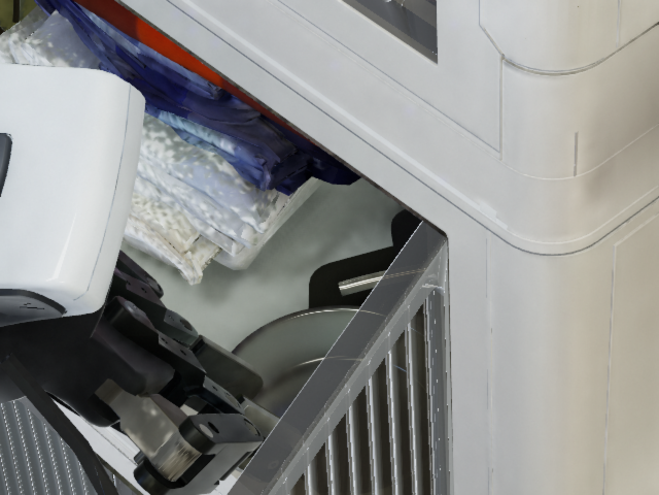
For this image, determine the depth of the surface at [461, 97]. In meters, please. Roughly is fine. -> About 0.65 metres
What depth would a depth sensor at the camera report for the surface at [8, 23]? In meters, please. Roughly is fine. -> About 1.11 metres
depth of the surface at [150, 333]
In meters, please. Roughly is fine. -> About 0.77 metres
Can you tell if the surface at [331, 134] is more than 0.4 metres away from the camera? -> Yes
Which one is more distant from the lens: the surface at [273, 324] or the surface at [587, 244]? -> The surface at [273, 324]
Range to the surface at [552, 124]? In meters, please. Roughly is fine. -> About 0.63 metres
